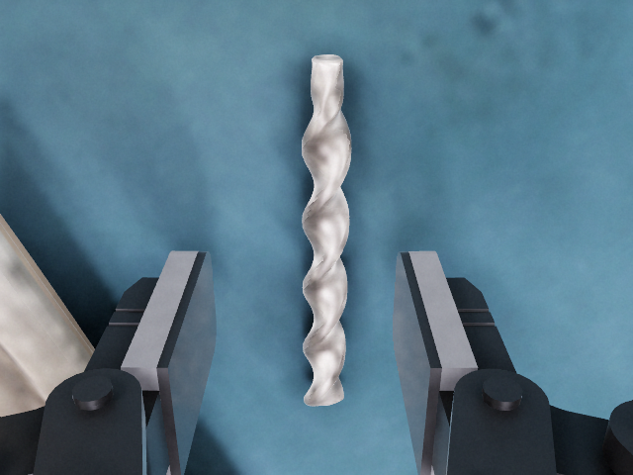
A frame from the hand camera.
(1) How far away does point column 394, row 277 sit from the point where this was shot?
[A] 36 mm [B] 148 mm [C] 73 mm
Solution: B
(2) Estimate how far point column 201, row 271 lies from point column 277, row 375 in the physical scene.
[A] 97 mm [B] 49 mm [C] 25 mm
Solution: B
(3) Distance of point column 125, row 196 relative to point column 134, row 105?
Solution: 19 mm
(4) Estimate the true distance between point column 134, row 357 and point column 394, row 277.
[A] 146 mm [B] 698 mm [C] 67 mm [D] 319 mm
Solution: C
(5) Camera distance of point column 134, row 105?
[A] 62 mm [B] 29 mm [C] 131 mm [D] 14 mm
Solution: C
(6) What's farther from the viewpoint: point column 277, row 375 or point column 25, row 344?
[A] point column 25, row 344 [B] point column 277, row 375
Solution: B
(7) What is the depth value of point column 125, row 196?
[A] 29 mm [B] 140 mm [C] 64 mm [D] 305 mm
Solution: B
